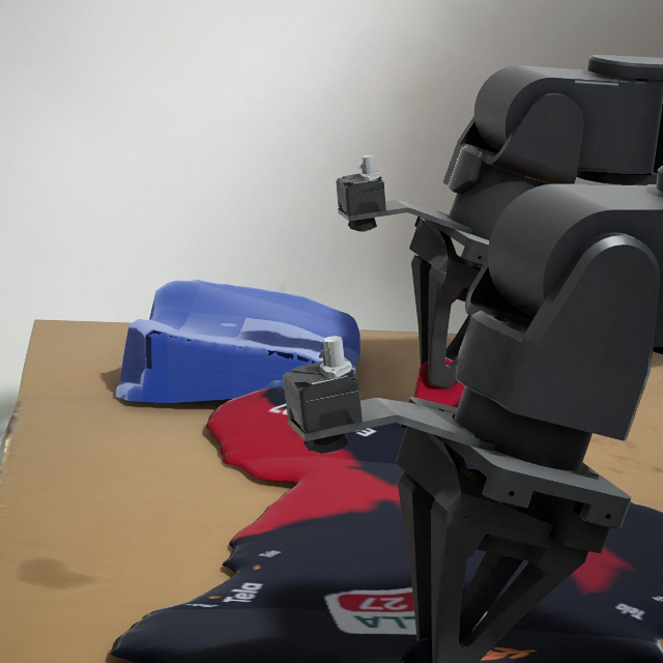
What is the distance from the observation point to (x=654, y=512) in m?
1.13

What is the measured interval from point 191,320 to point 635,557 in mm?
427

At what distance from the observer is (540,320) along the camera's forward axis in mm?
778

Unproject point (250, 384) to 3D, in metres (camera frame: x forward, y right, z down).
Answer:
(1.299, -0.054, 0.035)

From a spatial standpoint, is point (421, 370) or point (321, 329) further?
point (321, 329)

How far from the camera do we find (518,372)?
78.0 centimetres

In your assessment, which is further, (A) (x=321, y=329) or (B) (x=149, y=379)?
(A) (x=321, y=329)

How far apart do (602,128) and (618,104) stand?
0.061ft

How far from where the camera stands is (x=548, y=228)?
2.595 ft

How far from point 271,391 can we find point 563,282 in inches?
20.93

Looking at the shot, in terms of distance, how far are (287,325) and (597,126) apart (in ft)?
0.90

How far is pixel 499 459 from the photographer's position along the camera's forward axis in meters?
0.79

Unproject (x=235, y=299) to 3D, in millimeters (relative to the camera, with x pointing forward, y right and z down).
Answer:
(1412, -69, -23)

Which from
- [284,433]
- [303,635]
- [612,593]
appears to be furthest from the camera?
[284,433]

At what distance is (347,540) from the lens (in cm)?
105.8

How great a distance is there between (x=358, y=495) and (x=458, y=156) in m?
0.25

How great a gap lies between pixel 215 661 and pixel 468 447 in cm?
17.1

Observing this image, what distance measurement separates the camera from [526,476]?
0.78 metres

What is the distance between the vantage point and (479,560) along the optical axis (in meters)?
1.04

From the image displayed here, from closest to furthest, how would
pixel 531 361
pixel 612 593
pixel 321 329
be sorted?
pixel 531 361 → pixel 612 593 → pixel 321 329

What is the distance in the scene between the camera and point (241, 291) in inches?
56.48

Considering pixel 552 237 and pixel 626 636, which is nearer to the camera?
pixel 552 237

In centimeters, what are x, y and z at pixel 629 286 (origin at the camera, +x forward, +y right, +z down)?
(78.3, 11.8, -1.8)
